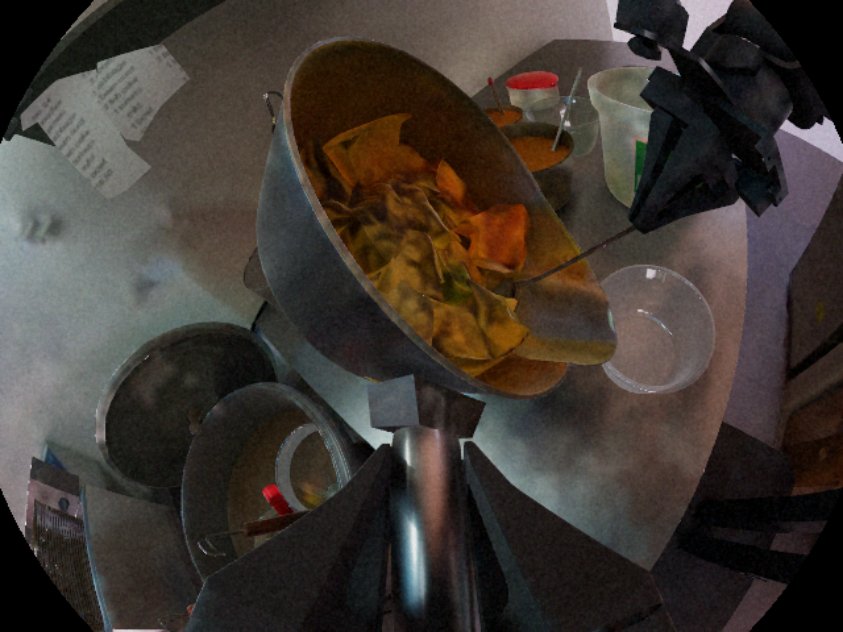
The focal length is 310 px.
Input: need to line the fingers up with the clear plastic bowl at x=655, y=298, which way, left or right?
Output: right
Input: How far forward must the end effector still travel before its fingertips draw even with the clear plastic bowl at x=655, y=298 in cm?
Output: 21.1
